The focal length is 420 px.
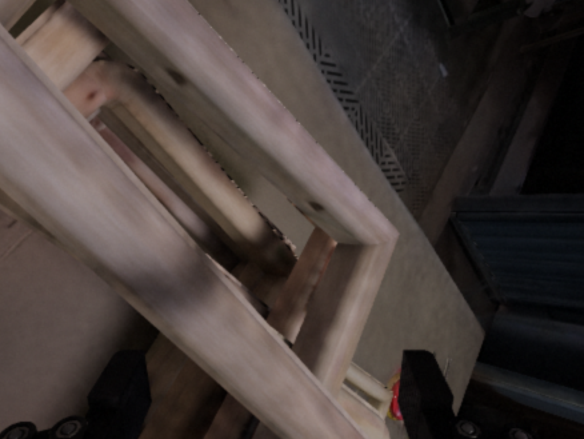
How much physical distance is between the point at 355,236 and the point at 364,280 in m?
0.034

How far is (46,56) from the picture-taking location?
0.794 feet

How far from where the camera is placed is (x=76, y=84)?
325 mm

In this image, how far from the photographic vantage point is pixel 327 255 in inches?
15.98

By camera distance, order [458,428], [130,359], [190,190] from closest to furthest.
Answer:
[458,428] → [130,359] → [190,190]

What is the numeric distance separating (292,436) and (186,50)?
209 mm

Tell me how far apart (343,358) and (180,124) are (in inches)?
9.65

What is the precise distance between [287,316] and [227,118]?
0.206m

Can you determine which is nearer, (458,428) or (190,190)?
(458,428)

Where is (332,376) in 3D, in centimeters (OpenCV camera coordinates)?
(2.8, 11.0, 29.0)

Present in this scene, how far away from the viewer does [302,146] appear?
265 mm

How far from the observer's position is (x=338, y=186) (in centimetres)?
28.8

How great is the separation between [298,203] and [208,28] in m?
0.133

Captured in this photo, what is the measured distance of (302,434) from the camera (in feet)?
0.724

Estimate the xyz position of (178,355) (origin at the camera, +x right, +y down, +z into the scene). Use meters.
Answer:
(-0.136, 0.162, 0.498)

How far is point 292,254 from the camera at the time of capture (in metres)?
0.478

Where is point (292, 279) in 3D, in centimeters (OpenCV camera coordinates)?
(0.1, 5.9, 41.2)

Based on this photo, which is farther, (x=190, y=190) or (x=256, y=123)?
(x=190, y=190)

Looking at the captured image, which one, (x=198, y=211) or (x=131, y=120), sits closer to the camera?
(x=131, y=120)

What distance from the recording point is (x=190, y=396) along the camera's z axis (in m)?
0.416

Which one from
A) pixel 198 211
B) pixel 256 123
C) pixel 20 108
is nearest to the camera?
pixel 20 108

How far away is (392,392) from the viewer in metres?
0.916
